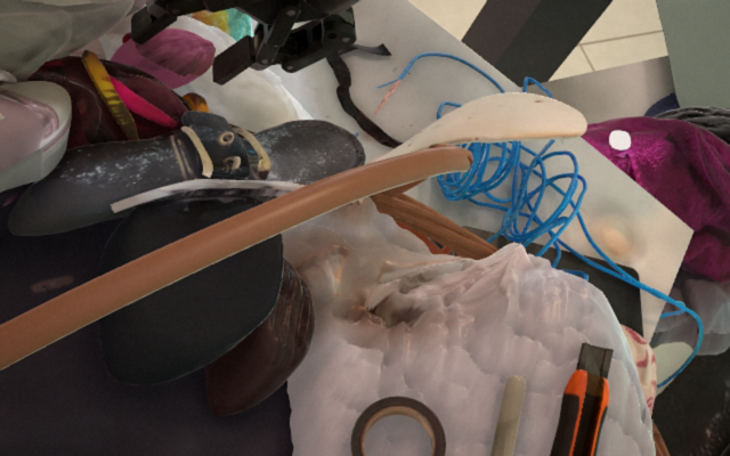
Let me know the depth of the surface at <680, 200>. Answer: 1344 millimeters
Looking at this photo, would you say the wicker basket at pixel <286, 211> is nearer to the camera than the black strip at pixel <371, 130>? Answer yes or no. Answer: yes
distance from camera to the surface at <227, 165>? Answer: 660 millimeters
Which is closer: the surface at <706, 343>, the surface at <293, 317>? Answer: the surface at <293, 317>
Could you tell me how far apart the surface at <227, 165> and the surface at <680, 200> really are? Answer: 837 millimeters
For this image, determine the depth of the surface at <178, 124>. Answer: 684 millimeters
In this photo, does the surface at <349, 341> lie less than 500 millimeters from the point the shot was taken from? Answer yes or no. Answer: no
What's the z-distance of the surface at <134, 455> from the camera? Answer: 618 millimeters
